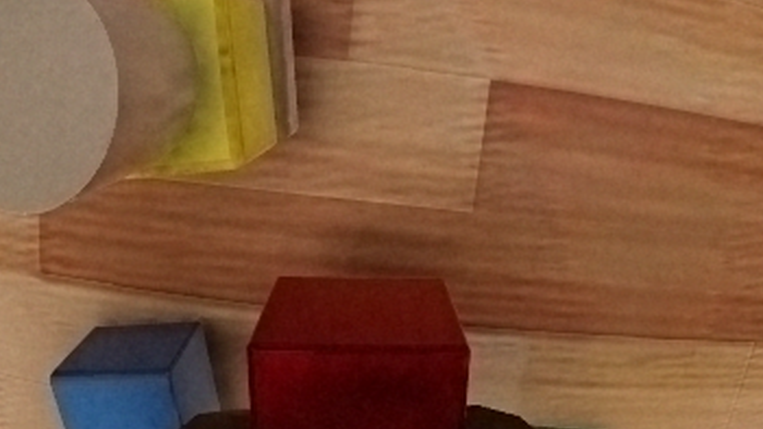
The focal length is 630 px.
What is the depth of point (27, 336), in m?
0.15
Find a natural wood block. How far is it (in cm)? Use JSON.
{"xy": [277, 5], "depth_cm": 11.7}
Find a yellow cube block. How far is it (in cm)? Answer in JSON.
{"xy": [214, 144], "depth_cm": 9.4}
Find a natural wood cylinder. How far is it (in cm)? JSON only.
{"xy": [120, 62], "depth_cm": 6.4}
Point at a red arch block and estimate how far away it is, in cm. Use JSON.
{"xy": [393, 417], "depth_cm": 8.1}
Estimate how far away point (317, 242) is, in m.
0.14
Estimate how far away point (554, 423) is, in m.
0.15
